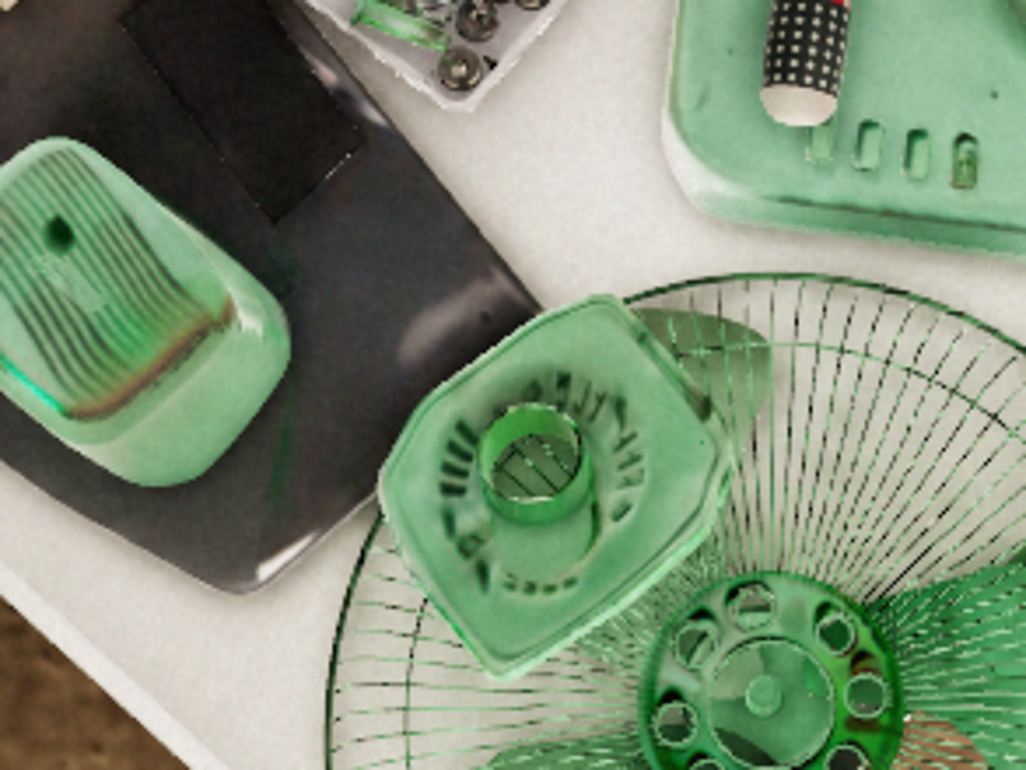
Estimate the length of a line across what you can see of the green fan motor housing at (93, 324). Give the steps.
Real span ≈ 9.3 cm
Edges: (24, 411), (178, 219)
Span in the image = √((178 − 24)² + (411 − 219)²) = 246 px
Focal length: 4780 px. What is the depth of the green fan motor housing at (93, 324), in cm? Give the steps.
Depth = focal length × real span / span in the image = 4780 × 9.3 / 246 = 180.7 cm
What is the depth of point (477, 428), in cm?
188.6
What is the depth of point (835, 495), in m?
1.921
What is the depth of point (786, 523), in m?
1.919
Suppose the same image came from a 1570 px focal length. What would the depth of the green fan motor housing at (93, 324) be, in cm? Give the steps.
Depth = focal length × real span / span in the image = 1570 × 9.3 / 246 = 59.4 cm
